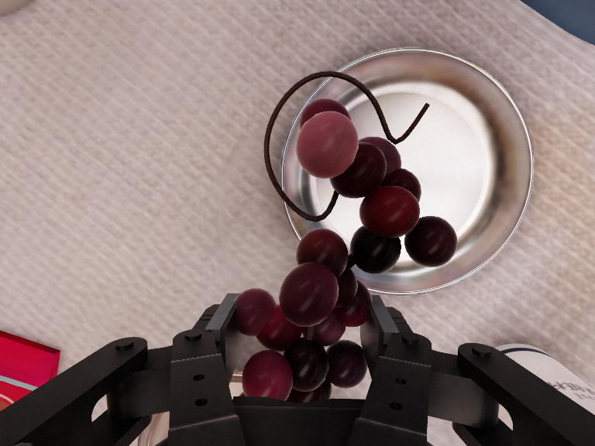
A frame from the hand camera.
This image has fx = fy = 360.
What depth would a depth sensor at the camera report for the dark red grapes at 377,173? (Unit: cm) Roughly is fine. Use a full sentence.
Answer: The dark red grapes at 377,173 lies at roughly 12 centimetres from the camera.
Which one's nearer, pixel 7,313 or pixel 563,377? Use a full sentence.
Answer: Between pixel 563,377 and pixel 7,313, the nearer to the camera turns out to be pixel 563,377.
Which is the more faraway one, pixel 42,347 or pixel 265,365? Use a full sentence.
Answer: Of pixel 42,347 and pixel 265,365, the more distant from the viewpoint is pixel 42,347.
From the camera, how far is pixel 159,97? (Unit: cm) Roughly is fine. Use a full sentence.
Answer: The camera sees pixel 159,97 at a depth of 23 centimetres.
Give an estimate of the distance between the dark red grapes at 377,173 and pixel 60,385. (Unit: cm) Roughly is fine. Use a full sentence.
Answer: Measured in 3D, the distance from the dark red grapes at 377,173 to pixel 60,385 is 10 centimetres.
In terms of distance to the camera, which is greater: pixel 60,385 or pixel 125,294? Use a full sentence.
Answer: Of pixel 60,385 and pixel 125,294, the more remote from the camera is pixel 125,294.
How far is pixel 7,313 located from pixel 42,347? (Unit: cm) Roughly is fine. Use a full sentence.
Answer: The 3D distance between pixel 7,313 and pixel 42,347 comes to 4 centimetres.
